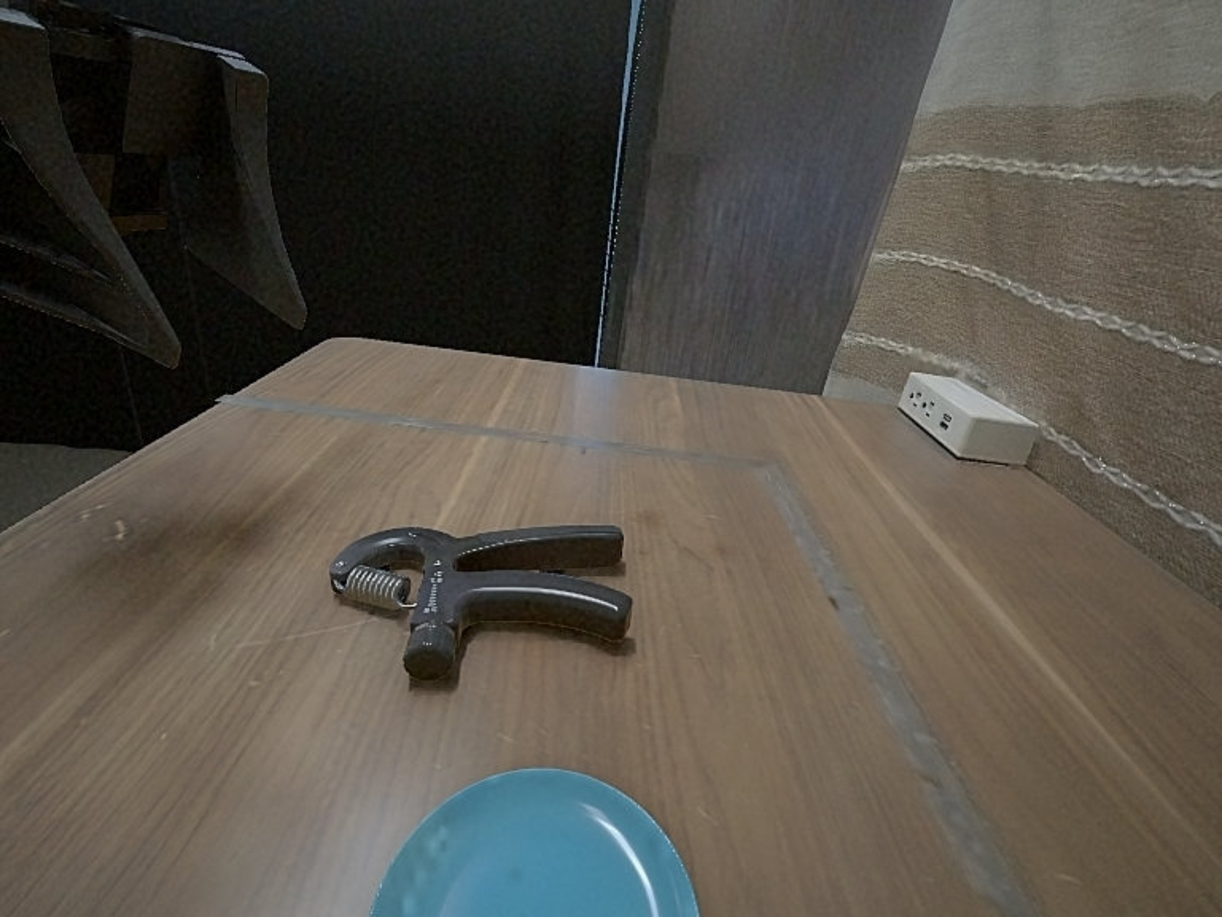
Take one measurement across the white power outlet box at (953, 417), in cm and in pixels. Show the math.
Real size ≈ 14.8 cm
Endpoints: (904, 390), (1027, 458)
Size in the image = √((1027 − 904)² + (458 − 390)²) = 141 px
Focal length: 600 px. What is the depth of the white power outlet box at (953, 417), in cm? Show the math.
Depth = focal length × real size ÷ size in the image = 600 × 14.8 ÷ 141 = 63.0 cm
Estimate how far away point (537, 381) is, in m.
0.641
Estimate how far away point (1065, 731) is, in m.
0.287
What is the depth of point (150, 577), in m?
0.303
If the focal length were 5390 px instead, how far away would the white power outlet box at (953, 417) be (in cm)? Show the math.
Depth = focal length × real size ÷ size in the image = 5390 × 14.8 ÷ 141 = 565.8 cm
